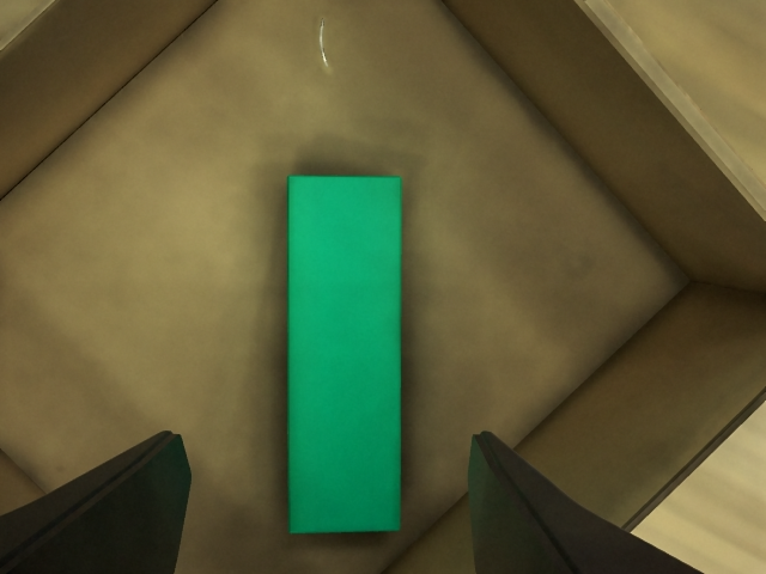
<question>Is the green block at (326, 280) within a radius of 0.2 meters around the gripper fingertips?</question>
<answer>yep</answer>
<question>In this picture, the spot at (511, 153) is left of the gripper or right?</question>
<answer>right</answer>
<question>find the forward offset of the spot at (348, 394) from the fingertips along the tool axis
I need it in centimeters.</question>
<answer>6.3</answer>
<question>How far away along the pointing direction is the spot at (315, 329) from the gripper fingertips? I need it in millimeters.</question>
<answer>73</answer>
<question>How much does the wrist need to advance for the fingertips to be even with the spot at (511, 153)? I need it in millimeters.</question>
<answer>117</answer>
